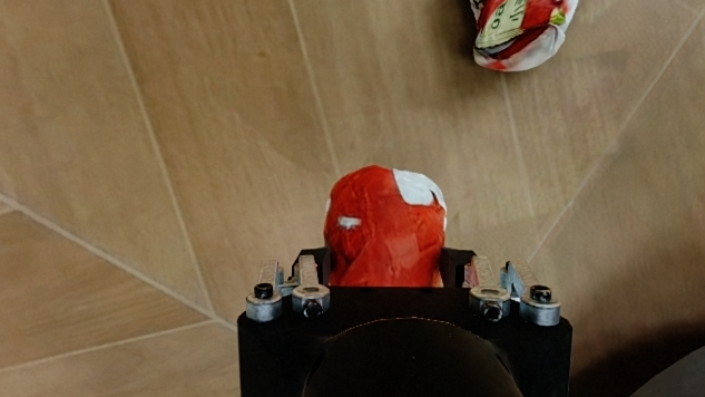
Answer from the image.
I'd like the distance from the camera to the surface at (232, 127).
The distance between the lens and the surface at (232, 127) is 33 cm.
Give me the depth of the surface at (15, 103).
Measured from the camera, the surface at (15, 103) is 34 cm away.
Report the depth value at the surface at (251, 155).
The camera sees the surface at (251, 155) at a depth of 34 cm.
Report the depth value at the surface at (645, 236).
In this image, the depth of the surface at (645, 236) is roughly 33 cm.
